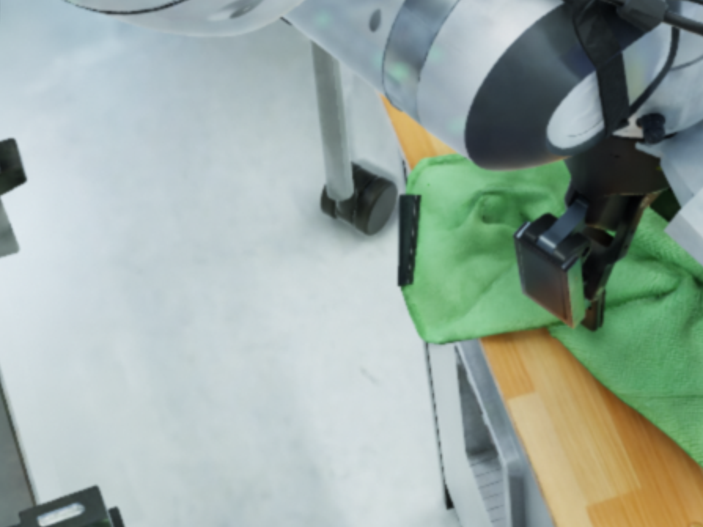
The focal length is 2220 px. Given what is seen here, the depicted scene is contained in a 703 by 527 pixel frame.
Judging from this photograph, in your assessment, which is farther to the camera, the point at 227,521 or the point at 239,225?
the point at 239,225

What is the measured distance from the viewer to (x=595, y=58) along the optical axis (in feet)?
2.74

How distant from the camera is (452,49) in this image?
33.06 inches

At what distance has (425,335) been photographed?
1.16 metres

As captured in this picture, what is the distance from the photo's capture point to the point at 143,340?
1.83 metres

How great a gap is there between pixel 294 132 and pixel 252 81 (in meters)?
0.07

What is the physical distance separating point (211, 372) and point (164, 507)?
0.413 feet

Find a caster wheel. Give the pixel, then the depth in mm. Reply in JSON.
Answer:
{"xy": [373, 210], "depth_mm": 1833}

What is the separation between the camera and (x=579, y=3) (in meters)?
0.82

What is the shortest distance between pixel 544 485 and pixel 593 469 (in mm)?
26

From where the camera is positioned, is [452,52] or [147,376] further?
[147,376]

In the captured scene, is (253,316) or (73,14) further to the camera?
(73,14)

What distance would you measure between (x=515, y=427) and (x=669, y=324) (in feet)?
0.31

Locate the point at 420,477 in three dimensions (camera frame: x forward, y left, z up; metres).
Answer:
(1.740, -0.054, -0.168)

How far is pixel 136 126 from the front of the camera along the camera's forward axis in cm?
195.4

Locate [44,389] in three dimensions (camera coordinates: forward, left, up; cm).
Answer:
(181.6, 25.1, -10.3)

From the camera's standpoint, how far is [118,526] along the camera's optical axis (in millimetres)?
887

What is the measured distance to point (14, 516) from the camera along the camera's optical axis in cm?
91.9
